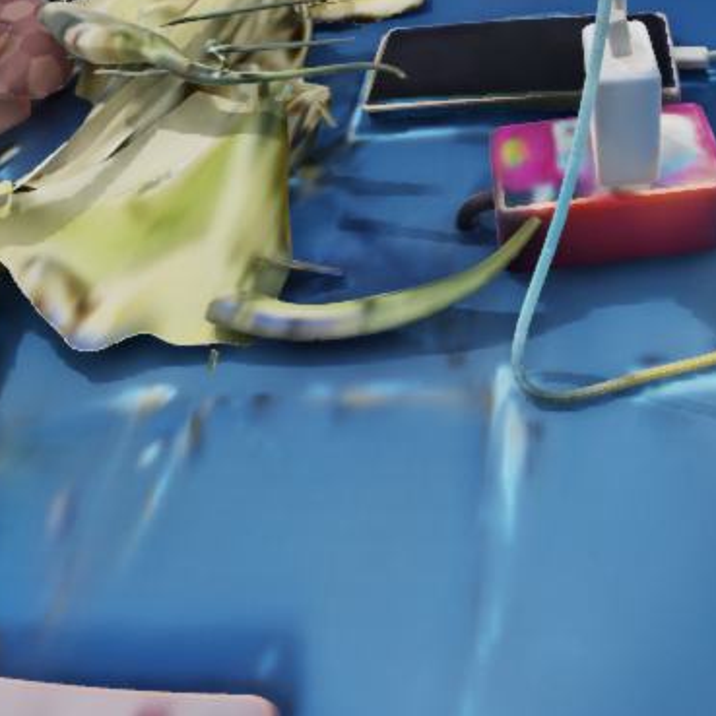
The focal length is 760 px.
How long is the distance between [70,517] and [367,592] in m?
0.135

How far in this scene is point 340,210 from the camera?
1.212 ft

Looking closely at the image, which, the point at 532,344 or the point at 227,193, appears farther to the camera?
the point at 227,193

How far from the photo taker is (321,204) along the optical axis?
0.376 metres

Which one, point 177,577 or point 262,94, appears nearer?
point 177,577

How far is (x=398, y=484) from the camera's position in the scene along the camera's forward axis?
0.918 feet

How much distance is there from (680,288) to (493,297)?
3.08 inches

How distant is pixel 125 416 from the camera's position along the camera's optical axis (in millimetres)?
331

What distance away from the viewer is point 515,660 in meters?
0.232

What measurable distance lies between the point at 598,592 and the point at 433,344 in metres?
0.122

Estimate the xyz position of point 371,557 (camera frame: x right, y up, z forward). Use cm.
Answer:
(0.5, -7.1, 26.6)

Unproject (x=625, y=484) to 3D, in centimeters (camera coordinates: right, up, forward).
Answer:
(9.3, -4.6, 25.5)

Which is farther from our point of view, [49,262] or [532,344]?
[49,262]

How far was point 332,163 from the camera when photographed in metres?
0.391

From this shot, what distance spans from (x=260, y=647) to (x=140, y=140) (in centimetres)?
27.0

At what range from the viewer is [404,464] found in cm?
28.4

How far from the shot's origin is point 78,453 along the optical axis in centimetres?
32.6
